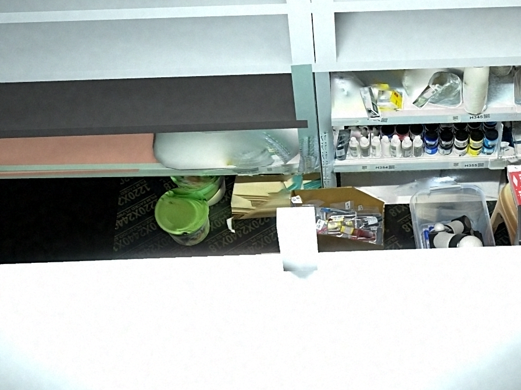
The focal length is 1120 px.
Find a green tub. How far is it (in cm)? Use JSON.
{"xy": [172, 212], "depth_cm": 457.1}
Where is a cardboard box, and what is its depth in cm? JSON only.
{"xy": [354, 194], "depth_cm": 456.3}
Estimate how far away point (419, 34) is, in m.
4.028
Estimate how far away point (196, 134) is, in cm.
441.1
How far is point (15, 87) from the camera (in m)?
4.315
